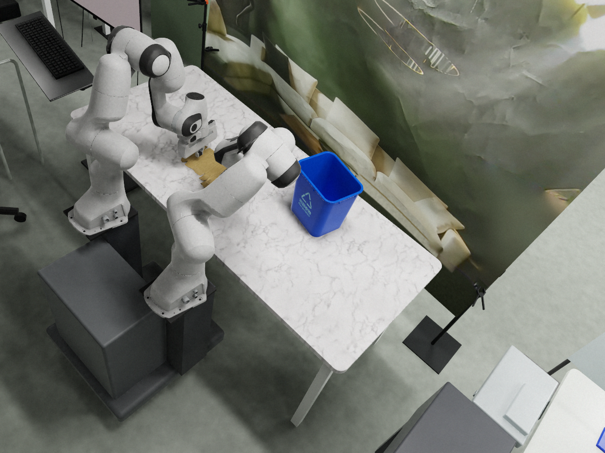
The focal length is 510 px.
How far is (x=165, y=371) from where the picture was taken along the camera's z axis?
2.21 metres

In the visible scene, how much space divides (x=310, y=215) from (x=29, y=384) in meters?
1.42

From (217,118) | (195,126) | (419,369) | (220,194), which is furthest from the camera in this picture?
(419,369)

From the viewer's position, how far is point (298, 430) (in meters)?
2.31

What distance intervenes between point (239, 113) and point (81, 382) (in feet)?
4.65

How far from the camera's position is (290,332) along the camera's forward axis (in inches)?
102.36

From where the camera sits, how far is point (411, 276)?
203.8cm

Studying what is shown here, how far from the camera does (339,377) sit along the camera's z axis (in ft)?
8.21

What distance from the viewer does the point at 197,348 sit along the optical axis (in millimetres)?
2133

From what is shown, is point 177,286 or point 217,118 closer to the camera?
point 177,286

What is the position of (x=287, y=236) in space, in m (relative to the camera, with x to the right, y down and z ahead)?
(-0.061, 0.039, 2.036)

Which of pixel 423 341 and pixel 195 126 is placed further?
pixel 423 341

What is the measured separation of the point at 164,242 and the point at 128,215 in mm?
865

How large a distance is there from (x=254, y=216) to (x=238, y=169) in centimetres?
64.5

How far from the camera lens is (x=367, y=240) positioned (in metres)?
2.11

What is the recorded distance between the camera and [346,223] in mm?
2142

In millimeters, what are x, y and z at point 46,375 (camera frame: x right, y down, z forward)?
(-1122, 654, 2235)
